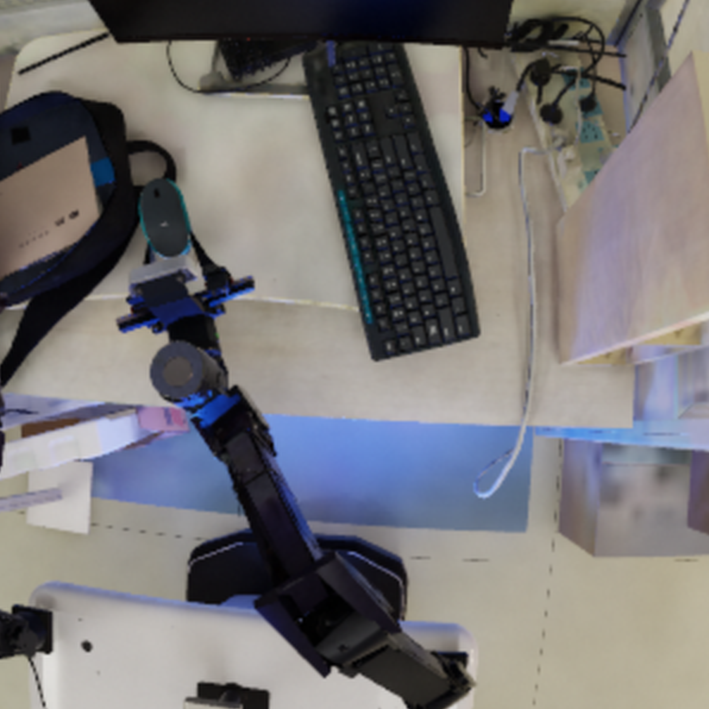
Question: In terms of distance to the camera, which is greater: pixel <84, 691> or pixel <36, 493>?
a) pixel <36, 493>
b) pixel <84, 691>
Answer: a

Question: For this image, determine the depth of the black keyboard at <400, 293>.
a) 880 mm
b) 508 mm
Answer: a

Question: Nearer to camera: pixel <141, 453>, or pixel <141, 246>?
a) pixel <141, 453>
b) pixel <141, 246>
Answer: b

Question: How far is the black keyboard at <400, 293> to the book at <65, 196>?
a) 845 mm
b) 1449 mm
c) 492 mm
d) 287 mm
Answer: c

Question: Find the real distance, not the image one, between pixel <182, 377> and pixel <141, 246>.
a) 341 mm
b) 175 mm
Answer: a

Question: How far into the scene is the book at <65, 196>, counting from the camera?
a) 2545 mm
b) 892 mm
c) 1794 mm
d) 1265 mm
Answer: b

